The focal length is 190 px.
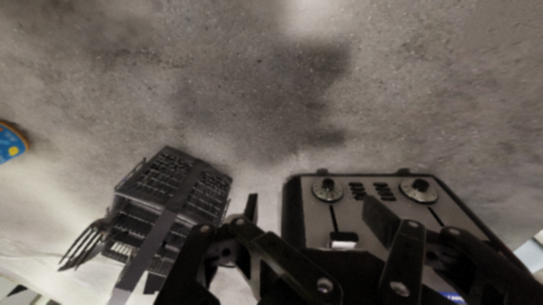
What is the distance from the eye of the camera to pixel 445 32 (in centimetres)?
21.6

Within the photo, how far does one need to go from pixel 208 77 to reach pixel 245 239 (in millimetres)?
241

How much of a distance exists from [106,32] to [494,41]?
1.557ft

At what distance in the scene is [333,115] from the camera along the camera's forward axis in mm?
285

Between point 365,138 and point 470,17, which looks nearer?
point 470,17

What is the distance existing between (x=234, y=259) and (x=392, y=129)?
295 millimetres

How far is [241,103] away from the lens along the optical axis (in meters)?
0.284

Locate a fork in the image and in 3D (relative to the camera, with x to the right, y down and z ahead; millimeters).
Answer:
(99,228), at (-239, 105, 259)

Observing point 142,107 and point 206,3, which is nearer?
point 206,3

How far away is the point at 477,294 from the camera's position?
8.4 centimetres

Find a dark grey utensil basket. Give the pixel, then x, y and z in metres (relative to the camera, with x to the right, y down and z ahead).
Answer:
[163, 235], at (-0.135, 0.104, 0.234)

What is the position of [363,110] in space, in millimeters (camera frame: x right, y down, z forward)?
(136, -62, 277)

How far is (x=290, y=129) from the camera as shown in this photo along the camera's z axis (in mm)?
304

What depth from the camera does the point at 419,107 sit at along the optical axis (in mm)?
268

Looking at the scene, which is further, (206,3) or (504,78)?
(504,78)

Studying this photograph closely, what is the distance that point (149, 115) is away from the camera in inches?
12.12

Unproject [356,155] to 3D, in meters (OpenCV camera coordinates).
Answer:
(0.147, 0.005, 0.323)

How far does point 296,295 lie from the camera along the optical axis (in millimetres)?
68

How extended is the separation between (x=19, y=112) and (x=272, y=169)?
448 mm
